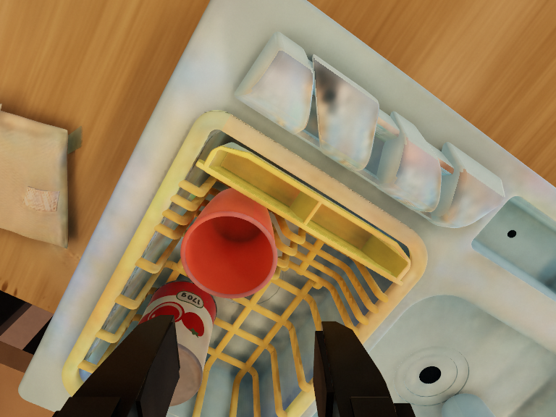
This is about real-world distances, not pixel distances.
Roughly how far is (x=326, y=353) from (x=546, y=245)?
0.191m

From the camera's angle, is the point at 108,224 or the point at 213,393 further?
the point at 213,393

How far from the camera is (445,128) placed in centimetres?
16.1

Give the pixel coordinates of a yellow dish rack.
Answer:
(256,179)

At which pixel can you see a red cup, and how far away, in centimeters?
(234, 243), 20.9 centimeters

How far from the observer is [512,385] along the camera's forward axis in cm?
29.3

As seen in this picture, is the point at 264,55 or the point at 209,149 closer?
the point at 264,55

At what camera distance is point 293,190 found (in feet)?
0.670

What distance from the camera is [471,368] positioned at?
0.287 meters

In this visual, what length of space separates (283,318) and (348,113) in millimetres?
160

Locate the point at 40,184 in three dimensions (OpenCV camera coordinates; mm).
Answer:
(-156, -16, 236)

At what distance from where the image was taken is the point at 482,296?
0.192 meters

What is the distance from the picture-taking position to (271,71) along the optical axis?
132mm

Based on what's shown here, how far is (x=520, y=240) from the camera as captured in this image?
223mm

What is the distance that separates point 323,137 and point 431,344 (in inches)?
8.35

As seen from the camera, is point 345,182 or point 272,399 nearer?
point 345,182

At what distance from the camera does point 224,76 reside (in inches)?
5.95

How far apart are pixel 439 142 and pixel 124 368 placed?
0.152 metres

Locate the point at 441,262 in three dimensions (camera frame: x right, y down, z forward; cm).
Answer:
(8.4, 2.8, 18.5)
